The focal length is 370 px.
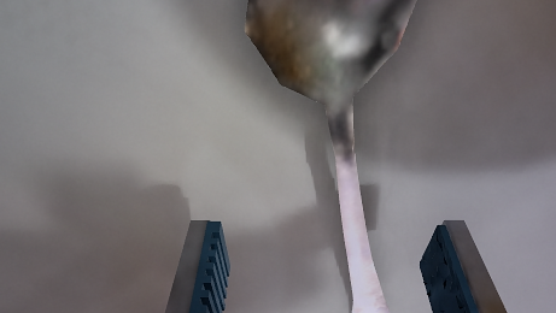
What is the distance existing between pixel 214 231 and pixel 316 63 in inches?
2.18

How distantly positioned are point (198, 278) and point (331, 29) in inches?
2.94

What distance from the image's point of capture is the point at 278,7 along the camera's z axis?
0.320 feet

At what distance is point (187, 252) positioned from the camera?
99mm

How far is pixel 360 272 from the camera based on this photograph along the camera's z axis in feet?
0.49

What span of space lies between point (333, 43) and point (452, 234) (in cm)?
6.3

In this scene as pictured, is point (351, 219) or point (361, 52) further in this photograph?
point (351, 219)

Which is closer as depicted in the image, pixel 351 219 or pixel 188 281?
pixel 188 281

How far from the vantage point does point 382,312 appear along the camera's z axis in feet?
0.56

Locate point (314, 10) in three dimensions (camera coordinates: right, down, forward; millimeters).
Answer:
(10, -38, 100)

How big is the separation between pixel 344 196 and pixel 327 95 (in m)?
0.04

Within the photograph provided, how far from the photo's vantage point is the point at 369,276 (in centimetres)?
15.1

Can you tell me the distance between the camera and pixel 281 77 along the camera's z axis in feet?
0.34

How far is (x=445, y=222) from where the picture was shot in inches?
4.12

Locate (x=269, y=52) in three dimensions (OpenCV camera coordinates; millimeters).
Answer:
(-2, -28, 101)

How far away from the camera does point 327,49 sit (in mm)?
104

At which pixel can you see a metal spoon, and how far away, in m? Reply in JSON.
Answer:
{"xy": [302, 9], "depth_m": 0.099}
